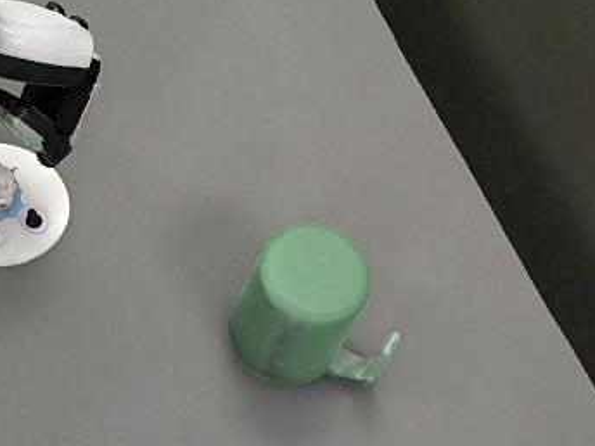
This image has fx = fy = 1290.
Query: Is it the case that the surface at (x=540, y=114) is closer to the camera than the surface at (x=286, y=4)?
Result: No
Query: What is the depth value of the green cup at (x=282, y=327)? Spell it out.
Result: Eighty-eight centimetres
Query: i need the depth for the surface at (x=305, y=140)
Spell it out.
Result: One hundred seven centimetres
